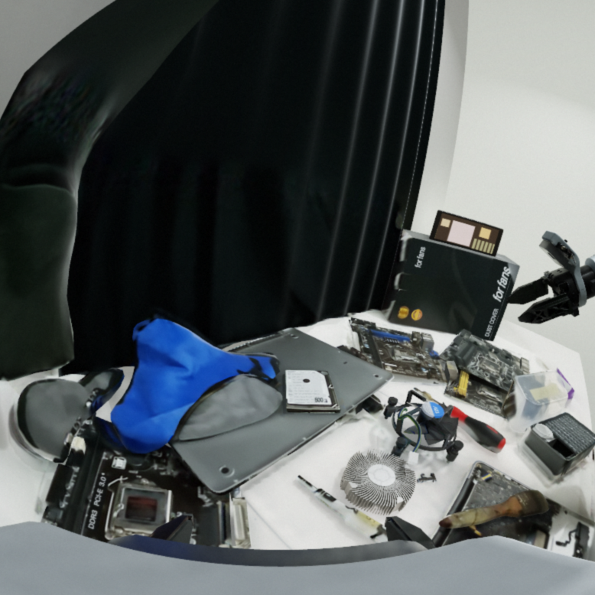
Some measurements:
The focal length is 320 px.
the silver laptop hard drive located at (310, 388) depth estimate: 41.4 cm
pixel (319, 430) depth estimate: 34.7 cm
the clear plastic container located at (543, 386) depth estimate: 44.7 cm
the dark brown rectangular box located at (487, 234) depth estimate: 72.5 cm
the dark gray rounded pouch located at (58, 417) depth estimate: 26.8 cm
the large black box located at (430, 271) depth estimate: 74.8 cm
